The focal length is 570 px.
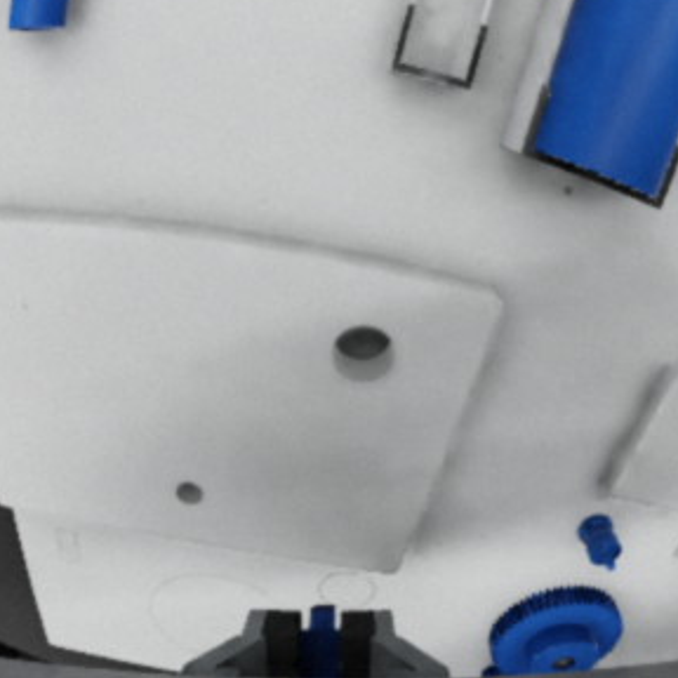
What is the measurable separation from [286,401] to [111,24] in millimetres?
116

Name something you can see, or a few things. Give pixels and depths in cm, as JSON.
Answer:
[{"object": "thin blue battery cylinder", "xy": [36, 5], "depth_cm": 11.3}, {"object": "large blue disc gear", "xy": [516, 632], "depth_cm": 21.0}, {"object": "large blue battery cylinder", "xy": [625, 41], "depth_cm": 10.1}]

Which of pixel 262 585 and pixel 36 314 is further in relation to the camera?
pixel 262 585

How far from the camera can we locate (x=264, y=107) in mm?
140

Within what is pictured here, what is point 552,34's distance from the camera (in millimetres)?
116

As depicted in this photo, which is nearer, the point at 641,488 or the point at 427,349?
the point at 427,349

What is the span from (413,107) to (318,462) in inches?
4.10

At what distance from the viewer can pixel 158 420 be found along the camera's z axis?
0.163 metres

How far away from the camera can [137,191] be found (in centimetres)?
14.9

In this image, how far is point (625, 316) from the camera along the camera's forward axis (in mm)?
160

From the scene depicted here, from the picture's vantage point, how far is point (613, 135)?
0.109 meters

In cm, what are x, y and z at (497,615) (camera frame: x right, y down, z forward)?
(7.0, 11.6, 21.9)

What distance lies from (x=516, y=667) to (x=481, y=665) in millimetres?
20

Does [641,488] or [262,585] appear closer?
[641,488]

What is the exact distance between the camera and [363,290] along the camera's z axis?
5.75 inches

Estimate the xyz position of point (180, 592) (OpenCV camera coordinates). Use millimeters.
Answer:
(-67, 102, 215)

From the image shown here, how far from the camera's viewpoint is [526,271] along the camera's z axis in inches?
6.17

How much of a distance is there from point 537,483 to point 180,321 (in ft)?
0.426
